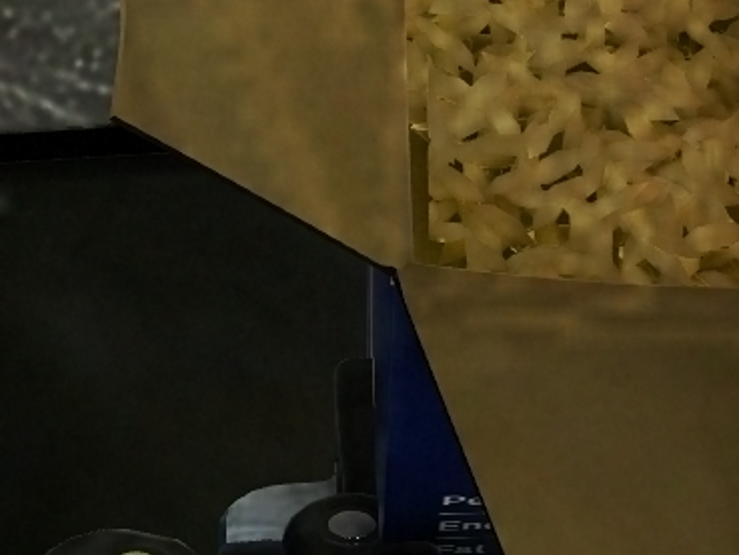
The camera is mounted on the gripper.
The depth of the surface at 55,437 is 39 cm.
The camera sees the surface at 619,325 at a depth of 8 cm.
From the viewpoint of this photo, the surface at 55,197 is 43 cm away.
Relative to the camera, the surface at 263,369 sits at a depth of 39 cm.
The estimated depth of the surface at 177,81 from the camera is 7 cm.
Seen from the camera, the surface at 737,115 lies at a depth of 15 cm.
